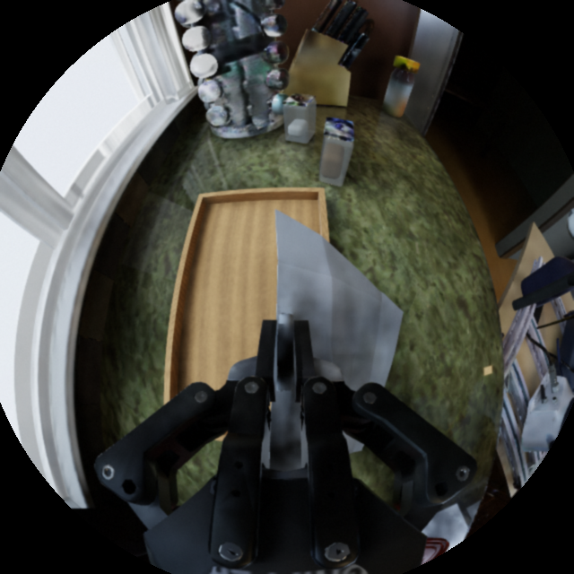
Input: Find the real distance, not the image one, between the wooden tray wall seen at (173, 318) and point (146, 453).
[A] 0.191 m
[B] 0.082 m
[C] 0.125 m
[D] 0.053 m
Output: A
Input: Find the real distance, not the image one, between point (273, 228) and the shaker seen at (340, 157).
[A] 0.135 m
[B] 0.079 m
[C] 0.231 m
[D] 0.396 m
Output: A
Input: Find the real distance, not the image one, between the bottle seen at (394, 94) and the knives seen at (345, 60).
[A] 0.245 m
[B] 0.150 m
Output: B
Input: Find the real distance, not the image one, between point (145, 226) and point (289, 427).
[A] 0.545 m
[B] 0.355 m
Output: B
